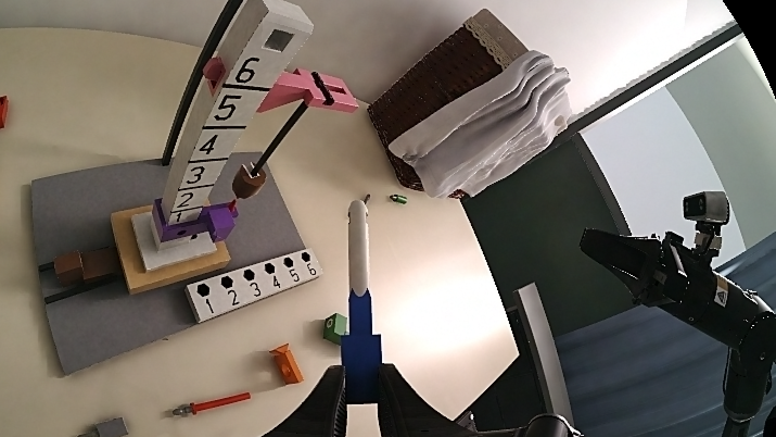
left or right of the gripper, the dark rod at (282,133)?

left

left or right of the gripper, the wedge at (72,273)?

left

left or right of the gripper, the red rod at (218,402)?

left

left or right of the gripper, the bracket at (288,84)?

left

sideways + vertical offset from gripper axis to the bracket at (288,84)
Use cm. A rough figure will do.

You'd move 4 centimeters to the left and 13 centimeters up.

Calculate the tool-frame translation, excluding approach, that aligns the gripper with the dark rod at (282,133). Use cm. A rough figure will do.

The in-plane displacement from the gripper axis to the dark rod at (282,133) amounts to 5 centimeters to the left and 11 centimeters up.

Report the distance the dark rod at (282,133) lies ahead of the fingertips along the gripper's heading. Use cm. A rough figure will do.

Still 10 centimeters.

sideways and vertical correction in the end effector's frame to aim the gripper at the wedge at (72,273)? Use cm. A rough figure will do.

Aligning the claw with the wedge at (72,273) in gripper coordinates takes 23 centimeters to the left and 3 centimeters up.

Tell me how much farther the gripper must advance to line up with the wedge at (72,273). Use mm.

I'd say 63 millimeters.

